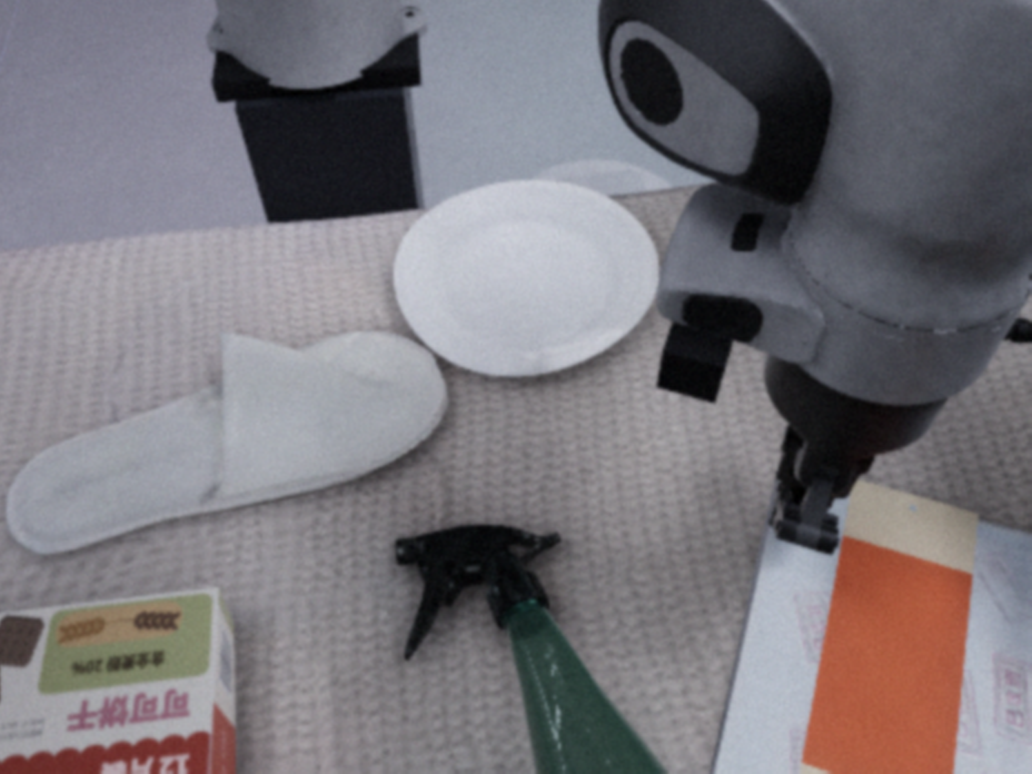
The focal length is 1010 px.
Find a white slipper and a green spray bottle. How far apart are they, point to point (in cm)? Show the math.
White slipper: pixel (343, 383), depth ≈ 63.0 cm
Green spray bottle: pixel (590, 739), depth ≈ 44.7 cm
Difference across the image ≈ 20.0 cm
Depth difference = 63.0 - 44.7 = 18.3 cm
Total distance = √(difference across the image² + depth difference²) = √(20.0² + 18.3²) = 27.1 cm
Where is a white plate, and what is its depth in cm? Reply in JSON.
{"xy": [526, 250], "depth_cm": 70.8}
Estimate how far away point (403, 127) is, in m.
0.857
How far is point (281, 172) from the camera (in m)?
0.887
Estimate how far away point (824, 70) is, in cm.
31.0
